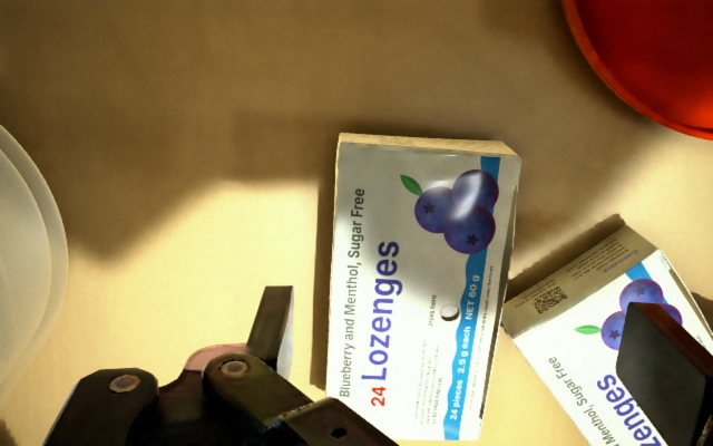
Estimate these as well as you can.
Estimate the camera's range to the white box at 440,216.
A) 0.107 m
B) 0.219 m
B) 0.219 m
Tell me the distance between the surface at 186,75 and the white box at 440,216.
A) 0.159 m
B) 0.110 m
B) 0.110 m
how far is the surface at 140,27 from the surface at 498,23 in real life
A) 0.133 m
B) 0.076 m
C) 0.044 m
A) 0.133 m
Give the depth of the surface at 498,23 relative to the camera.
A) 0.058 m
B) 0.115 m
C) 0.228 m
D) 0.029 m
C) 0.228 m
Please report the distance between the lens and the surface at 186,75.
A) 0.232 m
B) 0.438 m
A) 0.232 m
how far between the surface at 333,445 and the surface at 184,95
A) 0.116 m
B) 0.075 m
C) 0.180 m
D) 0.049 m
C) 0.180 m
